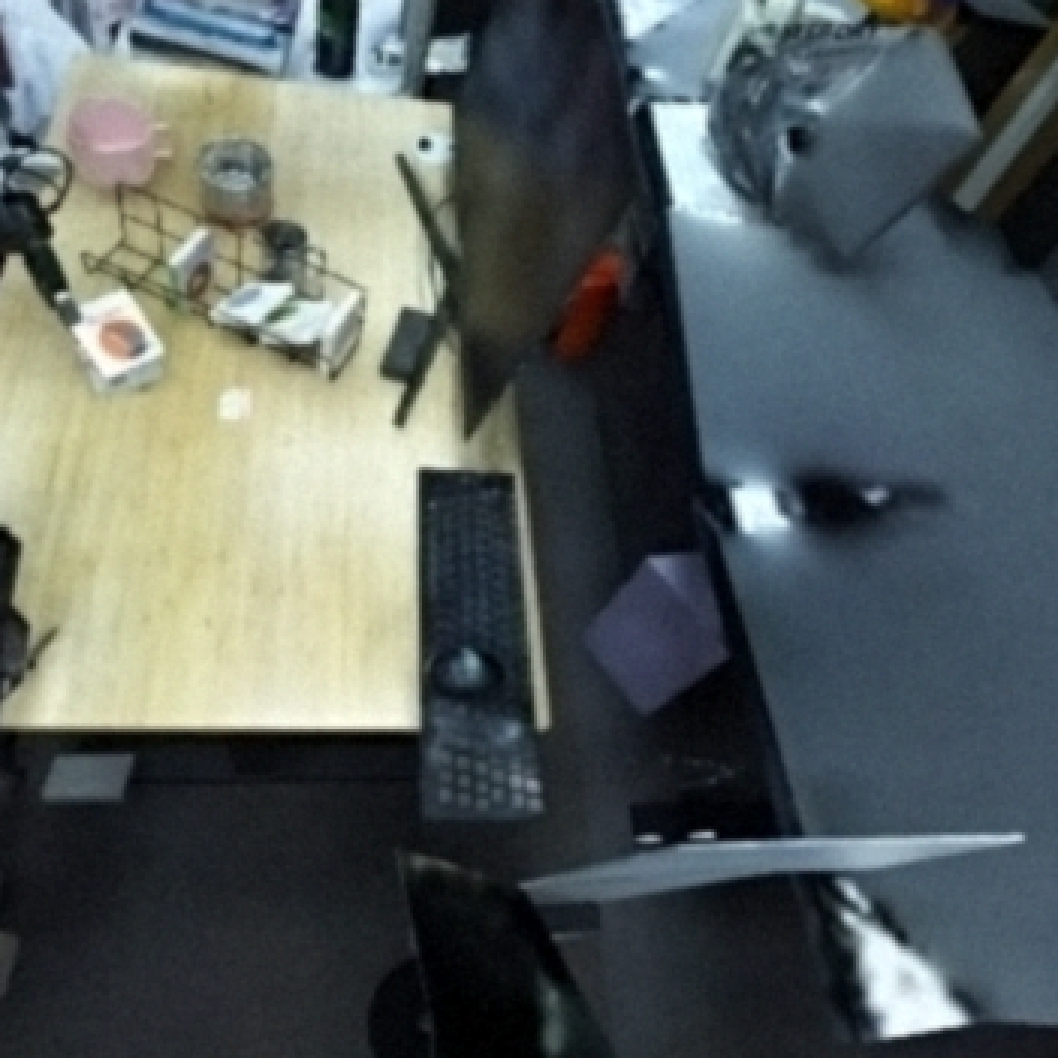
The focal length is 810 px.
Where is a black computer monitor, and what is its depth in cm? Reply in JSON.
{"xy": [553, 173], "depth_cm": 97.2}
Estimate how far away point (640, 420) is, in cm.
192.5
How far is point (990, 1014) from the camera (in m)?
0.953
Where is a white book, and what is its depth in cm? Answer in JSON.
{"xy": [128, 333], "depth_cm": 110.1}
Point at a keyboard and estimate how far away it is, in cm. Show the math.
Pixel: (489, 616)
Endpoints: (467, 470), (483, 822)
Span in the image = sqrt((483 - 467)**2 + (822 - 470)**2) = 352 px
Actual span ~ 43.4 cm
Distance from the camera = focal length * actual span / span in the image = 810 * 43.4 / 352 = 99.9 cm
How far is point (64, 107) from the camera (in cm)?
138.7
